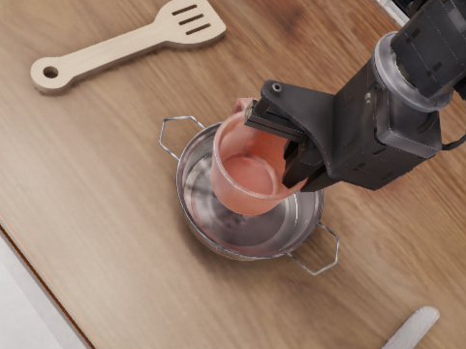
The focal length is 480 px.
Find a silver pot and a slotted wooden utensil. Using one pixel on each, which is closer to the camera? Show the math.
Silver pot: at (292, 234), depth ≈ 33.6 cm
Slotted wooden utensil: at (169, 26), depth ≈ 37.0 cm
Depths: 33.6 < 37.0
Closer to the camera: silver pot
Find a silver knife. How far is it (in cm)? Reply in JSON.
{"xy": [424, 318], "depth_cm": 34.2}
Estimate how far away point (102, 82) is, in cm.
34.2
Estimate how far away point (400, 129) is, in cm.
18.8
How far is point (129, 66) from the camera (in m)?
0.355
